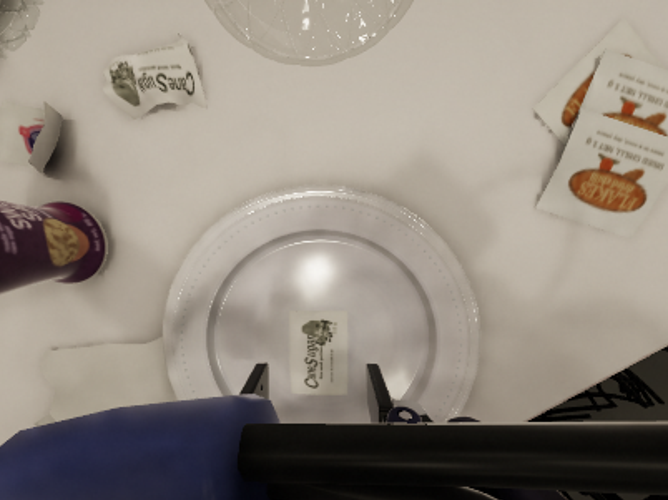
left or right from the gripper to the sachet @ x=647, y=100: right
distance from fingertips to the small packet @ x=618, y=193: 7.8 in
Wrist image vertical direction from the gripper's centerline for the sachet @ x=647, y=100: up
gripper advance to level with the cane sugar sachet @ x=328, y=362: 0.9 in
lateral move to align with the spot at x=32, y=362: 7.4 in left
the spot at x=457, y=366 left or right of hand: right
sideways alignment to the cane sugar sachet @ x=328, y=362: 0.2 in right
